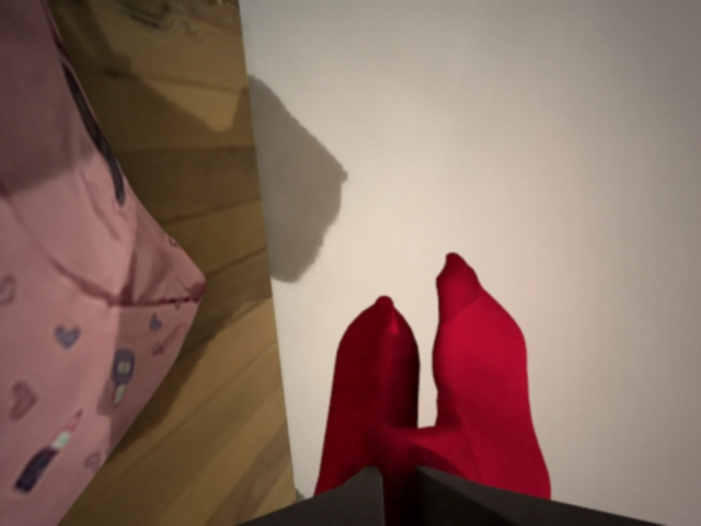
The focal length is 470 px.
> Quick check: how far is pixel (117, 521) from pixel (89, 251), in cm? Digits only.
18.1
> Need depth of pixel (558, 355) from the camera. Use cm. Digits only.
42.0
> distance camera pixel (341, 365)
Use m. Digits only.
0.242
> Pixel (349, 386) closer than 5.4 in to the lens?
no
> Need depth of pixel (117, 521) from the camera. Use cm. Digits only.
28.3
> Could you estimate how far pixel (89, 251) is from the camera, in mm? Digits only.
202
